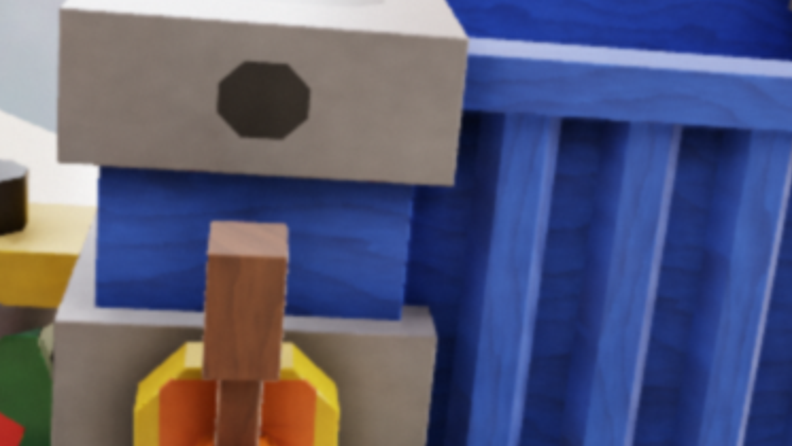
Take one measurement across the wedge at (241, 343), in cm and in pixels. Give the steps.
Physical size ~ 1.2 cm
Opposite edges: (203, 342), (281, 346)
Size in pixels = sqrt((281 - 203)**2 + (346 - 342)**2) = 78 px
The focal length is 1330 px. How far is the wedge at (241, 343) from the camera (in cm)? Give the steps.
Distance from the camera = focal length * physical size / size in pixels = 1330 * 1.2 / 78 = 20.5 cm
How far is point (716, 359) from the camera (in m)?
0.253
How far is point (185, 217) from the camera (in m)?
0.230
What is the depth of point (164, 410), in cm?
22.2
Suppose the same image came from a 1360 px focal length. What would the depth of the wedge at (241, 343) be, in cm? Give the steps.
Distance from the camera = focal length * physical size / size in pixels = 1360 * 1.2 / 78 = 20.9 cm
